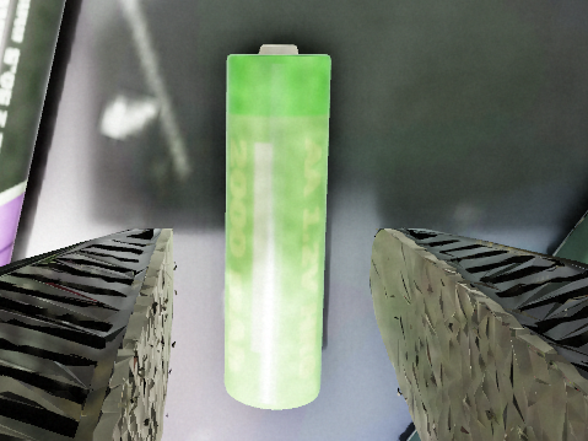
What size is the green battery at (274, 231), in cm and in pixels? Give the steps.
True span ≈ 5.0 cm
Edges: (271, 408), (279, 45)
Span in the image = √((279 − 271)² + (408 − 45)²) = 363 px
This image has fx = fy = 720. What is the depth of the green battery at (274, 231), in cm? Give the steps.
Distance = focal length × true span / span in the image = 720 × 5.0 / 363 = 9.9 cm
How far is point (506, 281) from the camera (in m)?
0.068
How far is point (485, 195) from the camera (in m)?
0.110
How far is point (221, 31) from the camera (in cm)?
10.6
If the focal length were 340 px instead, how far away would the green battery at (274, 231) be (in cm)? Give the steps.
Distance = focal length × true span / span in the image = 340 × 5.0 / 363 = 4.7 cm
